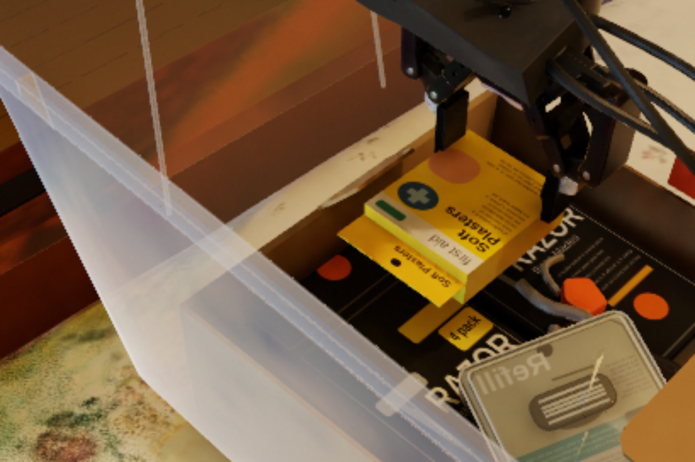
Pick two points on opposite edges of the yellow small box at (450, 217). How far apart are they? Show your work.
Actual size ≈ 8.1 cm
Opposite edges: (411, 170), (498, 275)
Apparent size = √((498 − 411)² + (275 − 170)²) = 136 px
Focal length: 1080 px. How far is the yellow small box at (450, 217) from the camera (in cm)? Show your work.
Distance from the camera = focal length × actual size / apparent size = 1080 × 8.1 / 136 = 64.3 cm
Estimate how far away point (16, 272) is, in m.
0.733
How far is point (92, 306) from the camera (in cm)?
73.6
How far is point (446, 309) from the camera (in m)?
0.650
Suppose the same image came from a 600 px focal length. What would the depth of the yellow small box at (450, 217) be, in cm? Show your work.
Distance from the camera = focal length × actual size / apparent size = 600 × 8.1 / 136 = 35.7 cm
